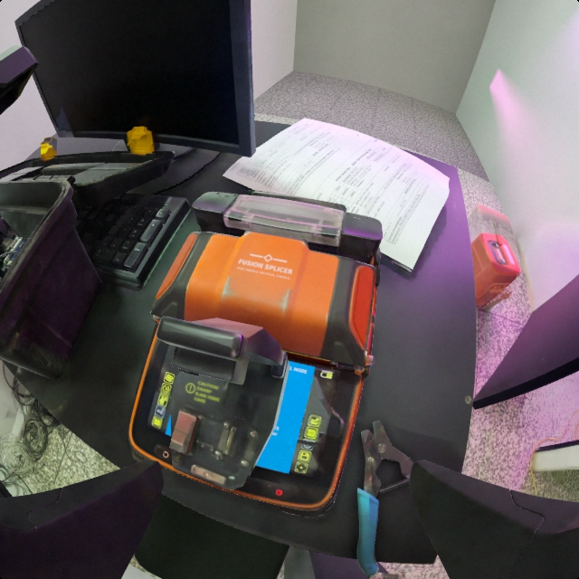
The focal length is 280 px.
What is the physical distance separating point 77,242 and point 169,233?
4.77 inches

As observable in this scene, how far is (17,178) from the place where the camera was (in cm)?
28.8

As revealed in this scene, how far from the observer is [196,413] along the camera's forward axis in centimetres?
12.8

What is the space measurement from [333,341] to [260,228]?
85 millimetres

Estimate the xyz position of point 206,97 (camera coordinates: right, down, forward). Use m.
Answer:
(-0.098, -0.228, 0.270)

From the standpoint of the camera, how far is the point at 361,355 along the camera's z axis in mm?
143

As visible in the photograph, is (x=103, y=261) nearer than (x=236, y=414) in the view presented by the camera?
No

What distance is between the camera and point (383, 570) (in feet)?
0.951

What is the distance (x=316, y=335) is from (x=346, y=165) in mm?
297

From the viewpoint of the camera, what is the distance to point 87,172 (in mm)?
284

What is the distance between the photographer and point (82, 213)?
13.01 inches

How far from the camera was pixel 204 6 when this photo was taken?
169mm

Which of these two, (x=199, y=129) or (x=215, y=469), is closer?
(x=215, y=469)

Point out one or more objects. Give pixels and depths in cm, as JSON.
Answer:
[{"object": "tangled cables", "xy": [43, 445], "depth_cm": 73.1}, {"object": "blue handled wire stripper", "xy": [379, 443], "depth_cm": 20.4}]

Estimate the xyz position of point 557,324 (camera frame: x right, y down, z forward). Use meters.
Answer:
(1.049, 0.136, 0.737)

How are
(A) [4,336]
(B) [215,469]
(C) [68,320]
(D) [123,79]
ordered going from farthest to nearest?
1. (D) [123,79]
2. (C) [68,320]
3. (A) [4,336]
4. (B) [215,469]

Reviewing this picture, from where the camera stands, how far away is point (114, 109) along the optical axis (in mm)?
314

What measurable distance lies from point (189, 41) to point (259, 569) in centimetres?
82.3
